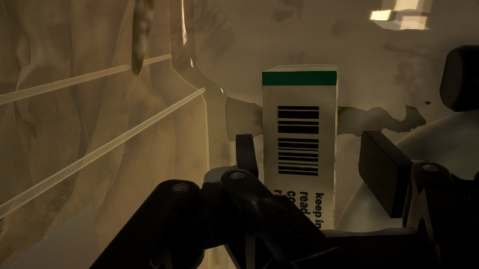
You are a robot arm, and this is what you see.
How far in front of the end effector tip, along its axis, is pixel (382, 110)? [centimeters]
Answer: 3.2 centimetres
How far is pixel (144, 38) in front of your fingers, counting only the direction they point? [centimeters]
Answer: 1.0 centimetres
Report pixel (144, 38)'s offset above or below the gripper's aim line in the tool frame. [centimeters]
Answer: 4.9 centimetres up
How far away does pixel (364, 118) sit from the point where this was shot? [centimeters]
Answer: 20.3 centimetres
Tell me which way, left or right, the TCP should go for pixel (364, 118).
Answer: right
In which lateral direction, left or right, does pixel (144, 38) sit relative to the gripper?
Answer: left
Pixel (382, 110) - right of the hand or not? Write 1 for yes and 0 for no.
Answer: 1
